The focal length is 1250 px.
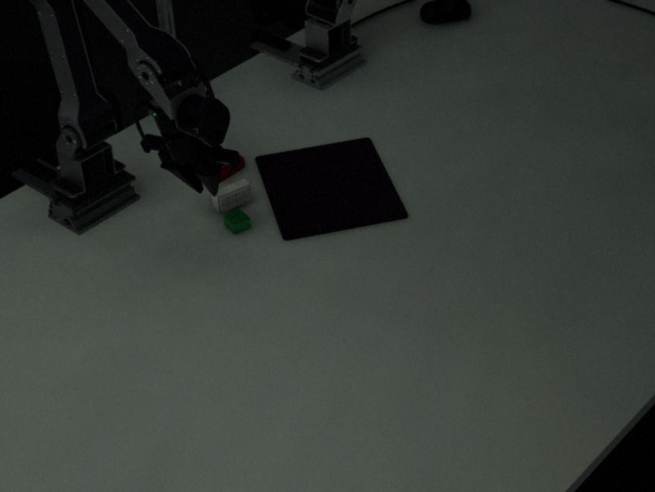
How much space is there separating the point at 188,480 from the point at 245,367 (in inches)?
8.54

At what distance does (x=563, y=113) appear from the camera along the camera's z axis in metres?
2.261

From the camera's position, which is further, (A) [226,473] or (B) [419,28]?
(B) [419,28]

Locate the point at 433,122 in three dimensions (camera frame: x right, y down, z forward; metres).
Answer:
(0.191, -0.223, 2.251)

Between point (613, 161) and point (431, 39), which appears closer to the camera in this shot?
point (613, 161)

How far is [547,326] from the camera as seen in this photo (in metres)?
1.803

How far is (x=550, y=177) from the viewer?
2100 millimetres

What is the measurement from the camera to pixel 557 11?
2.577 meters

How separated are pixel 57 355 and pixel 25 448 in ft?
0.592

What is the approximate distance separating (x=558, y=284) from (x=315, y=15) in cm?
76.6

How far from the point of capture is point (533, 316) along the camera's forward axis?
1.822 metres

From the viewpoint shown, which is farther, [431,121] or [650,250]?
[431,121]

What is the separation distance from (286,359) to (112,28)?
20.75 inches

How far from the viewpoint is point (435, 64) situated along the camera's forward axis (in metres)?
2.419

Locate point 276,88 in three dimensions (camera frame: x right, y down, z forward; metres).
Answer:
(-0.098, -0.299, 2.366)

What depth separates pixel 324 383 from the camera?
172.5 centimetres

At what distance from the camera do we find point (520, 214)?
202.2 centimetres
